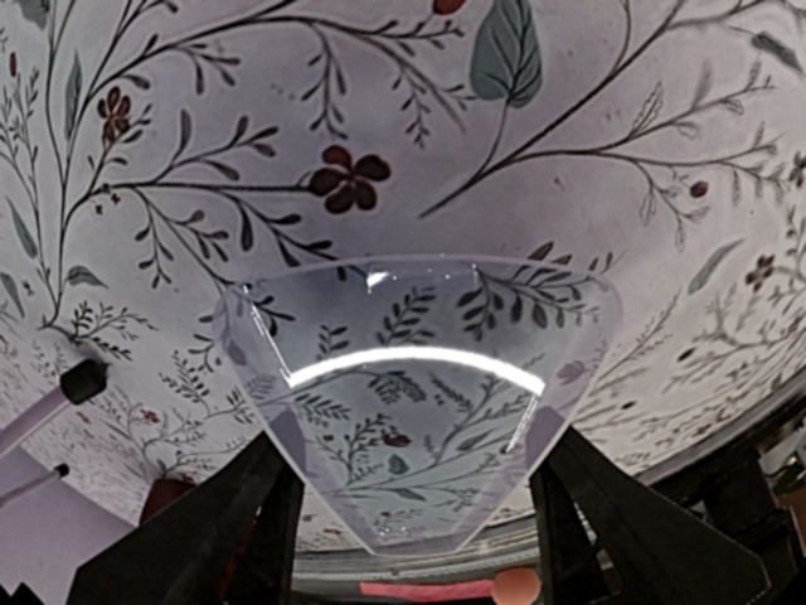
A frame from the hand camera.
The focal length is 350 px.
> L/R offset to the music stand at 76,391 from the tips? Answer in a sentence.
The arm's lateral step to align the jaws with the music stand at 76,391 is 0.163 m to the left.
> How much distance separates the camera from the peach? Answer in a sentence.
The peach is at a depth of 0.331 m.
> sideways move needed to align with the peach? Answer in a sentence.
The left/right gap between the gripper fingers and the peach measures 0.141 m to the right.
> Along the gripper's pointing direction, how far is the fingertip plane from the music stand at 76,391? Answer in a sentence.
Projected onto the approach axis, the distance from the fingertips to the music stand at 76,391 comes to 0.008 m.
